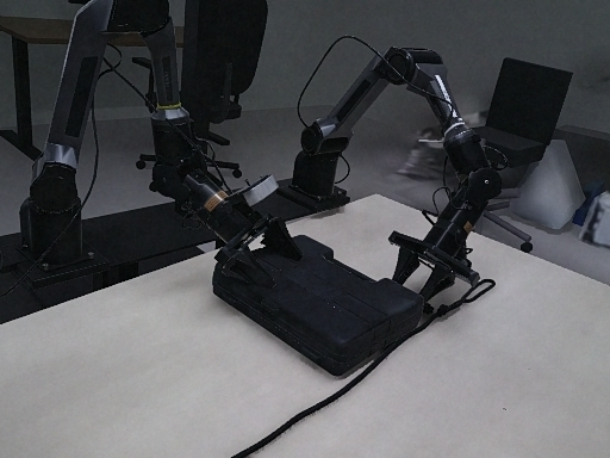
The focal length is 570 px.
Which is closer: the black cord at x=291, y=421, the surface at x=149, y=218? The black cord at x=291, y=421
In terms of depth, which comes first from the camera: the surface at x=45, y=428 or the surface at x=175, y=111? The surface at x=45, y=428
Please tell me the depth of the surface at x=282, y=184 as seen from the camera. Around 54.0 inches
